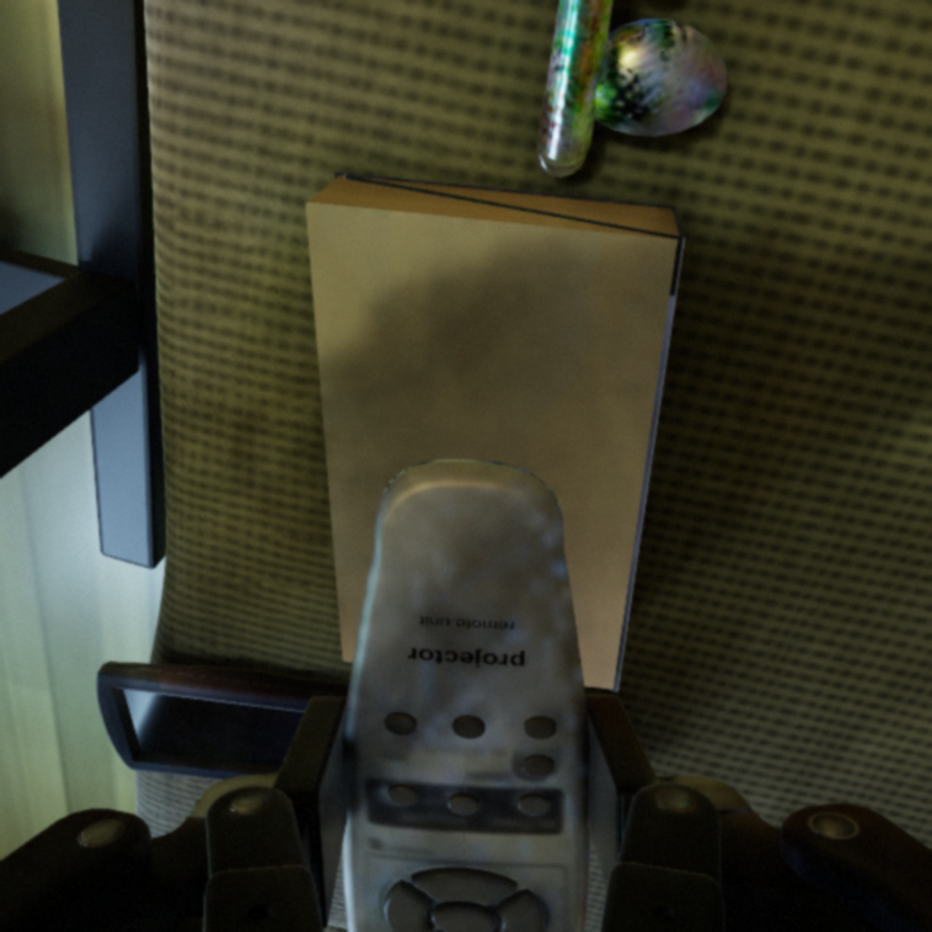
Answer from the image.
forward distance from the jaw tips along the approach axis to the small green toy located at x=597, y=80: 0.08 m
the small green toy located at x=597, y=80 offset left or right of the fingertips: 0.03 m right
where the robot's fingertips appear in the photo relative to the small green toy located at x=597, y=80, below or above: below
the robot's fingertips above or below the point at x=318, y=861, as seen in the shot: above
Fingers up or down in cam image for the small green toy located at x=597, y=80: up
